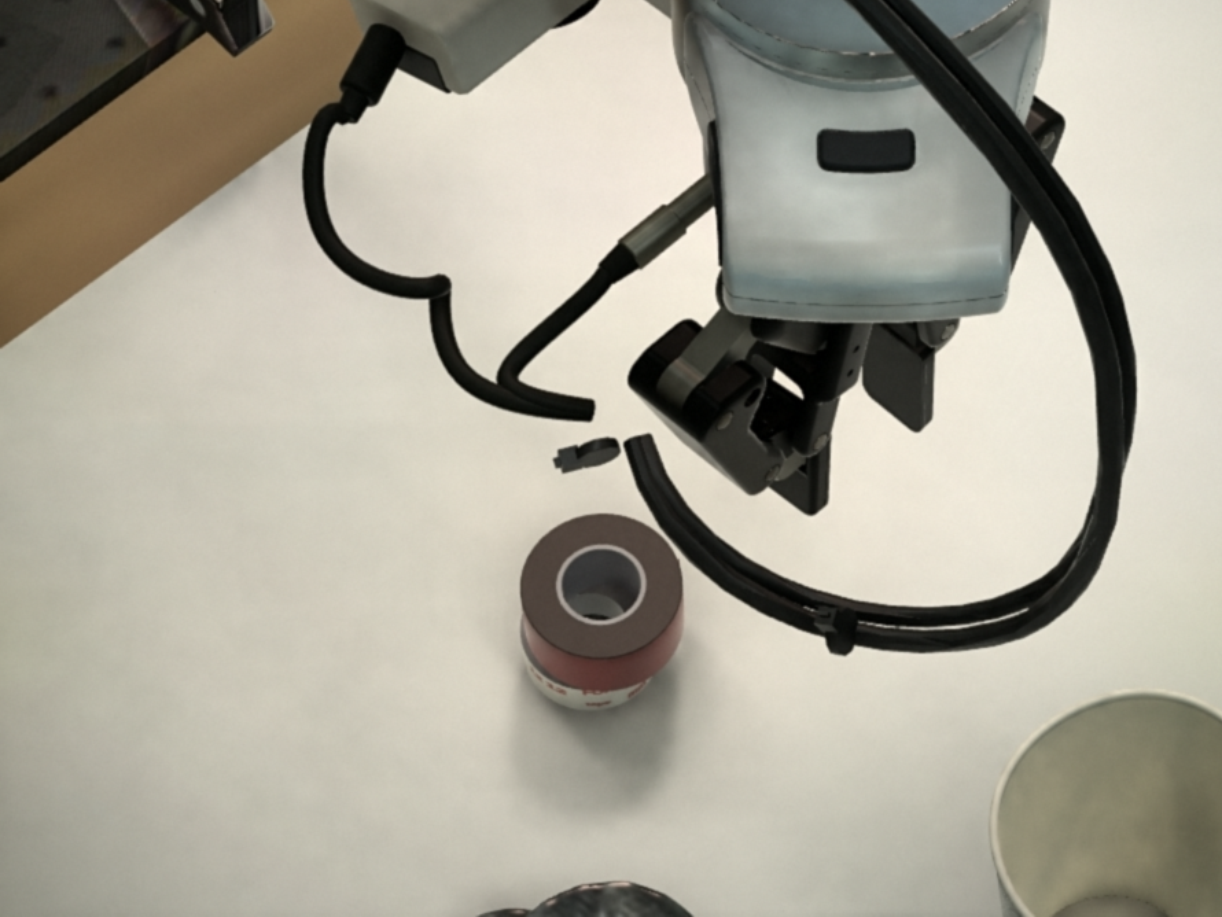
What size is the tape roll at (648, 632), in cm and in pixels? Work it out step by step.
True size ≈ 5.8 cm
Opposite edges: (597, 513), (607, 691)
Apparent size = sqrt((607 - 597)^2 + (691 - 513)^2) = 178 px
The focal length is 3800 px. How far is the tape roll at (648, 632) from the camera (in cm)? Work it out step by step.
Depth = focal length * true size / apparent size = 3800 * 5.8 / 178 = 123.8 cm
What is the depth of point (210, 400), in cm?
131.9
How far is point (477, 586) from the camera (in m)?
1.280
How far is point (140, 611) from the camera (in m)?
1.279
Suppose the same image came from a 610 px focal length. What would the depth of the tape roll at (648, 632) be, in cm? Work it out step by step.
Depth = focal length * true size / apparent size = 610 * 5.8 / 178 = 19.9 cm
